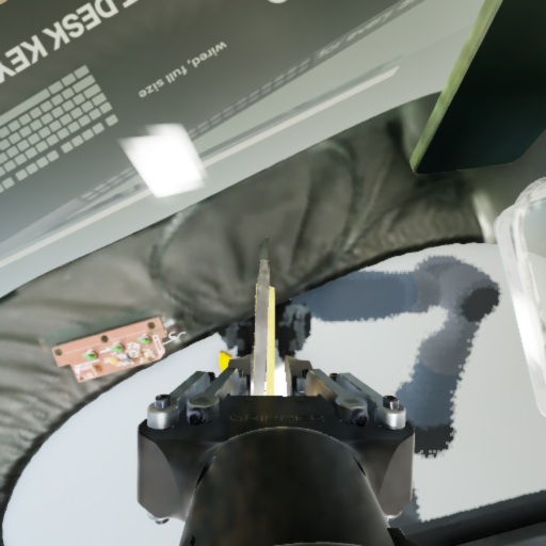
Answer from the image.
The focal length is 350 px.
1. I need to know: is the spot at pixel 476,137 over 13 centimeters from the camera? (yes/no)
yes
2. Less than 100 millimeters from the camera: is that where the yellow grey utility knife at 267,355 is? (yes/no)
no
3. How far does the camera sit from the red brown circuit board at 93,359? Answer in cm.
Looks like 22.1 centimeters.
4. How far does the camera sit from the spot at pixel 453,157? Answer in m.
About 0.210 meters.
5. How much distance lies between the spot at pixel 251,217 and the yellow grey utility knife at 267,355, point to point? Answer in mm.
I'd say 90 millimeters.
